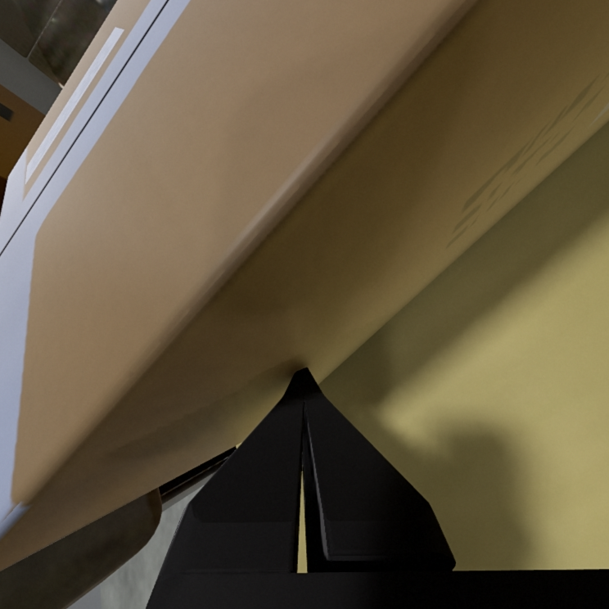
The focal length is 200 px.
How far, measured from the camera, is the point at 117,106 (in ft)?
0.25

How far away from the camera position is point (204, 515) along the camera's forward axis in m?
0.03

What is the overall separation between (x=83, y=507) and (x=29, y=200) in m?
0.14

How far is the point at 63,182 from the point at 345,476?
0.14 m

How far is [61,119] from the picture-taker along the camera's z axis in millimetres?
119

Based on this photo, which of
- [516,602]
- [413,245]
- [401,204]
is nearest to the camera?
[516,602]

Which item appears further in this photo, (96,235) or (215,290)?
(96,235)

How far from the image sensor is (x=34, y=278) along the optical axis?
0.07 m

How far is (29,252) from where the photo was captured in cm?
8.0

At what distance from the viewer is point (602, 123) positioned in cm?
12.3

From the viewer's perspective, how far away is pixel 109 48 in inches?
4.32

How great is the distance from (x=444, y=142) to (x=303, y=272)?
0.04 meters

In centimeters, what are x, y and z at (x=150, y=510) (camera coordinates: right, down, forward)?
(-13.4, 17.8, 17.6)

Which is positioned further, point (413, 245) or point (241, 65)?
point (413, 245)

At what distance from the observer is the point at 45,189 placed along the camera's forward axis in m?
0.10

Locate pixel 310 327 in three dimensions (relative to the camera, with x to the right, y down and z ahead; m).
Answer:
(0.002, 0.008, 0.068)

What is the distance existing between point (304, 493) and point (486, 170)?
0.415 feet

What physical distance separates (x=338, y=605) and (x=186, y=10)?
152 millimetres

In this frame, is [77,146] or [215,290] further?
[77,146]

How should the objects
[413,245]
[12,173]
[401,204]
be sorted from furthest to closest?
[12,173] → [413,245] → [401,204]

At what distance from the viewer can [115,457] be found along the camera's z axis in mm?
50

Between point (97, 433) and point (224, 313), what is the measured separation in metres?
0.04

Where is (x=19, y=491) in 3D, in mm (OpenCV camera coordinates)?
(-57, 38, 41)
